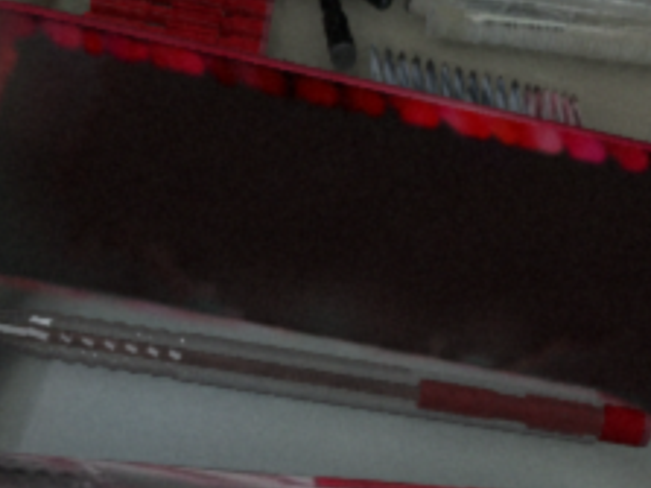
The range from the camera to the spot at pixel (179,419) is 260 mm.
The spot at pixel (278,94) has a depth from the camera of 259 mm.
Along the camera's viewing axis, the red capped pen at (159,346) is 263 mm out.
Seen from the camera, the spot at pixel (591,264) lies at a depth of 274 mm.
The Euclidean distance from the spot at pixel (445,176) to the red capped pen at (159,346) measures 63 mm.
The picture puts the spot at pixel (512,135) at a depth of 259 mm.
